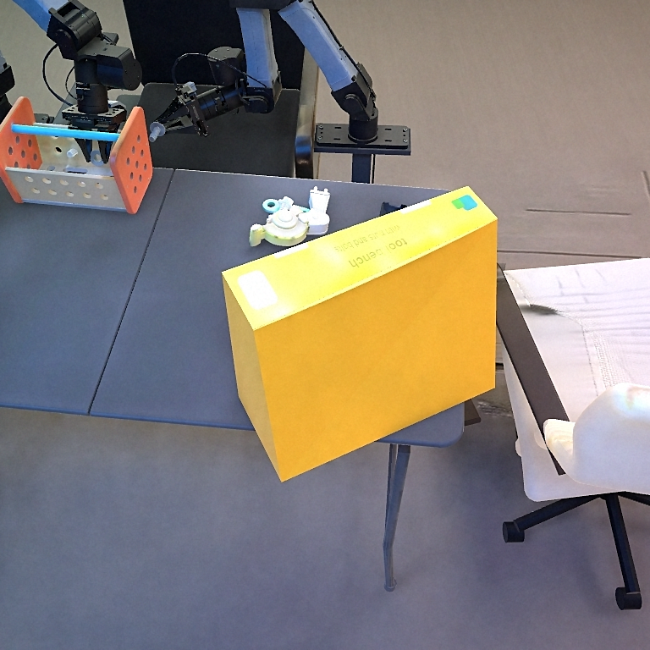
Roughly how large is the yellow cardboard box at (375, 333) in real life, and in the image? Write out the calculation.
True size: about 40.8 cm
Opposite edges: (237, 382), (495, 291)
Apparent size = sqrt((495 - 237)^2 + (382 - 291)^2) = 274 px
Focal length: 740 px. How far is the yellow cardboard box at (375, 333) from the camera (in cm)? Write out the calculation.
Depth = focal length * true size / apparent size = 740 * 40.8 / 274 = 110.2 cm
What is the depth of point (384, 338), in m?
1.059
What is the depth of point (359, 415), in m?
1.120
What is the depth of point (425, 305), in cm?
106.5
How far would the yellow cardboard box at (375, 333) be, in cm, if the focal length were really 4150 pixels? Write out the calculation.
Depth = focal length * true size / apparent size = 4150 * 40.8 / 274 = 618.0 cm
